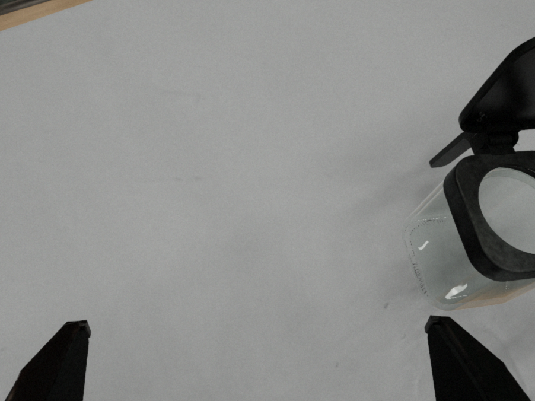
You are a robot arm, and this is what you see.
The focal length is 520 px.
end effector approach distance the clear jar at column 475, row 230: 12.3 cm.
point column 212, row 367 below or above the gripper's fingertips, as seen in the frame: Below.
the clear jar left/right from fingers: Right 12.3 cm.
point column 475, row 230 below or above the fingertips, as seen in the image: Above.
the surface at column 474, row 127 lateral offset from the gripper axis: Right 13.1 cm.
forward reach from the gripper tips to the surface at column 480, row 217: 13.1 cm.
